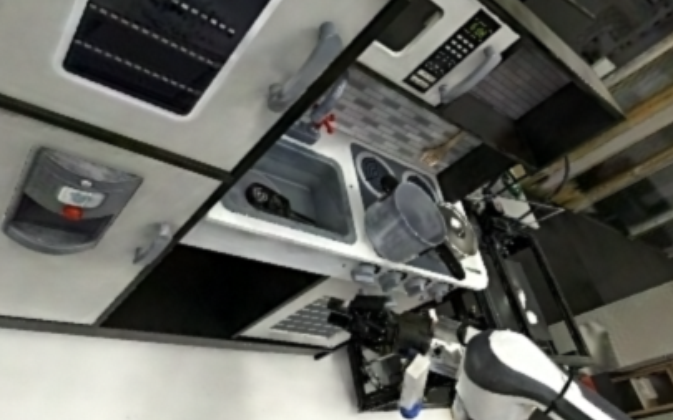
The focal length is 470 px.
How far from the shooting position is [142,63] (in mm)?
401

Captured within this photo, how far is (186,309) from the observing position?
1.000m

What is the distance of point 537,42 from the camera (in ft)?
2.148

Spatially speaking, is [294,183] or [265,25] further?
[294,183]

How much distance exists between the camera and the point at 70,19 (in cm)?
35.5

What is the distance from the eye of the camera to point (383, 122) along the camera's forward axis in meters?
0.924

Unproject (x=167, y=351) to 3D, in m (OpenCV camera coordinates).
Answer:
(-0.374, 0.311, 1.008)

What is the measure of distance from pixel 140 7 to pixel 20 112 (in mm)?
165

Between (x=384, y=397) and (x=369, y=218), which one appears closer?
(x=369, y=218)

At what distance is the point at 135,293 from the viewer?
94.2 centimetres

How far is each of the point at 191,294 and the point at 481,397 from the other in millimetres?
655

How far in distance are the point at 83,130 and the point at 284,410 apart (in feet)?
2.937

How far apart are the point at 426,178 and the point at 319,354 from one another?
0.555 m

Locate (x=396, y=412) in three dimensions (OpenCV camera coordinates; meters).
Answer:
(0.171, 0.589, 1.370)

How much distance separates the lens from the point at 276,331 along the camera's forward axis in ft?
3.512

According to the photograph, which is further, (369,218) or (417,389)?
(369,218)

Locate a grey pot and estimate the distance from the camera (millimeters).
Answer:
(406, 205), 861 millimeters

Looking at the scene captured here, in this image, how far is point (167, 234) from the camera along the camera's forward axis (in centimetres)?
59.3
